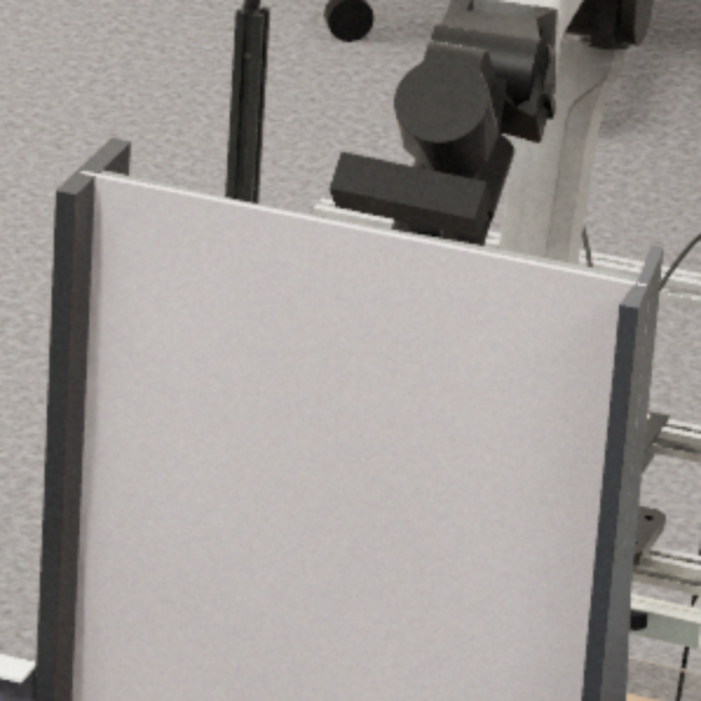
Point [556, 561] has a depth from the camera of 9 feet.
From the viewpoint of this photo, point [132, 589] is 9 feet away.
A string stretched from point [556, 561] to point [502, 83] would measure 1 foot.
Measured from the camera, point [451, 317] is 9 feet away.
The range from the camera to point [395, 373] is 9 feet.
